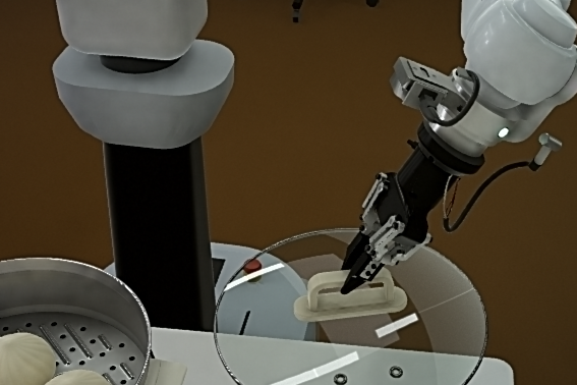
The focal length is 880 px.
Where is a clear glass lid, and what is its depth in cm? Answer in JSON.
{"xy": [367, 353], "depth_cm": 86.4}
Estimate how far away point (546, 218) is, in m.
2.624
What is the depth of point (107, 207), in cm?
266.5
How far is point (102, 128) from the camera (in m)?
1.327
